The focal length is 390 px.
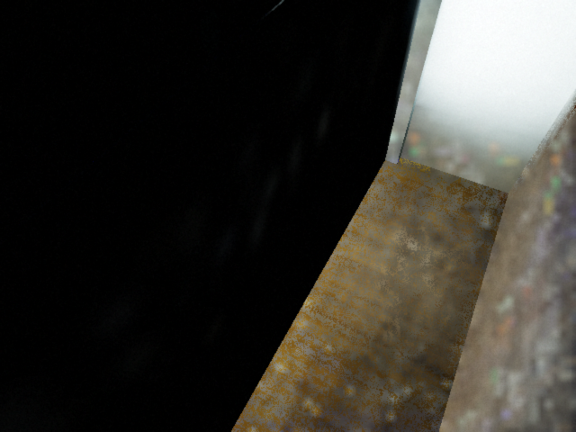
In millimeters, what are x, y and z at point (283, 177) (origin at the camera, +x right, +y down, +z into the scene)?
(-11, -106, 1075)

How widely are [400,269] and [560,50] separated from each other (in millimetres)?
1205

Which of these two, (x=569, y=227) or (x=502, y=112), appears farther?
(x=502, y=112)

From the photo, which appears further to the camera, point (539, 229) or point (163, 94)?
point (539, 229)

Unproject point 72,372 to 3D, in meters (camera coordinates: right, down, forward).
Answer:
(-0.332, 0.240, 0.600)

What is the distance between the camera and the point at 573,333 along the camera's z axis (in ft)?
2.686

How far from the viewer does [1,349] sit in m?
0.471

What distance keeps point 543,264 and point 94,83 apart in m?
1.280

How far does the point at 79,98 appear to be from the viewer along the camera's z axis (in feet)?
1.436

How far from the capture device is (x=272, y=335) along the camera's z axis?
1.623 meters

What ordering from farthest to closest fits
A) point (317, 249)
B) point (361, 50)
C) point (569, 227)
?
point (317, 249) > point (361, 50) > point (569, 227)

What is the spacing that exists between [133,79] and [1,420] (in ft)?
1.567

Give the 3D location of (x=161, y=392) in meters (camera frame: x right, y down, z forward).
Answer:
(-0.293, 0.409, 0.903)

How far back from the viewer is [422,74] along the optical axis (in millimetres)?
2008

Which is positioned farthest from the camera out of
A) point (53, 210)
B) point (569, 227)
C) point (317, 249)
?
point (317, 249)

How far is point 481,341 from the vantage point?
151.3 cm

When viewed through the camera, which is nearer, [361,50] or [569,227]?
[569,227]

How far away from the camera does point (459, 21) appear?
178.5 centimetres

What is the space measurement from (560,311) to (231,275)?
0.801 metres

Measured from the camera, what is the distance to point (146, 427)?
89.9 cm

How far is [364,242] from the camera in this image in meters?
2.151

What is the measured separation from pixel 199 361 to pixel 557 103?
192.9 cm

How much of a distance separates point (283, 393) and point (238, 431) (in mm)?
235
